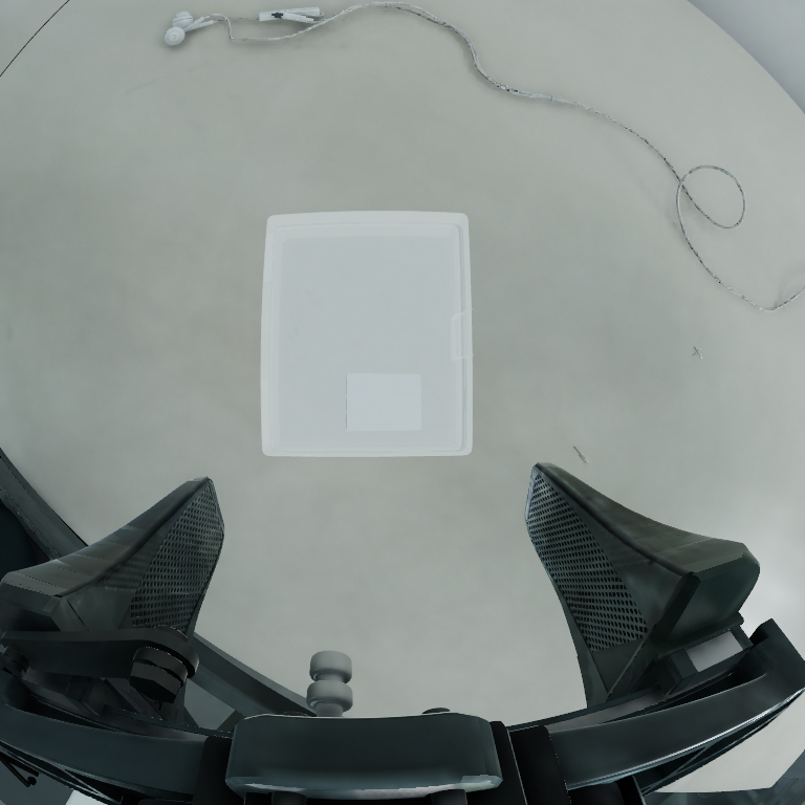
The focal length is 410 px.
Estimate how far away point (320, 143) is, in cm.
19.4
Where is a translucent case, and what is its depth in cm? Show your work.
Position in the image: (364, 278)
Edge pixels: (367, 210), (367, 456)
Apparent size = 456 - 210 = 246 px
True size ≈ 10.6 cm
Depth = focal length · true size / apparent size = 410 · 10.6 / 246 = 17.7 cm
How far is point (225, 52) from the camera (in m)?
0.188
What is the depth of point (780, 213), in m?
0.210
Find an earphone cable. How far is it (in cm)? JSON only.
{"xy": [698, 168], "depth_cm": 16.6}
